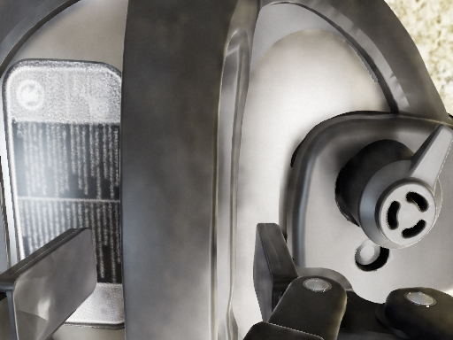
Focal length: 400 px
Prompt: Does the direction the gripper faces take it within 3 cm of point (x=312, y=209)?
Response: nope

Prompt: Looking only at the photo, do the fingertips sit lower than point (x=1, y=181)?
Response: yep

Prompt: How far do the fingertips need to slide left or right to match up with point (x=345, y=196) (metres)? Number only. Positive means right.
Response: +0.059

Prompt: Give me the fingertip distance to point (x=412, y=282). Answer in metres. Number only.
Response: 0.096

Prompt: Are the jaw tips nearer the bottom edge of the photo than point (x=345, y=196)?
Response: yep

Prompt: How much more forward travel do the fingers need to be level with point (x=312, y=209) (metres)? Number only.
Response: 0.017

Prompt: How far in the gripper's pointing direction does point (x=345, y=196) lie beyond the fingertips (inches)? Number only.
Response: 0.5

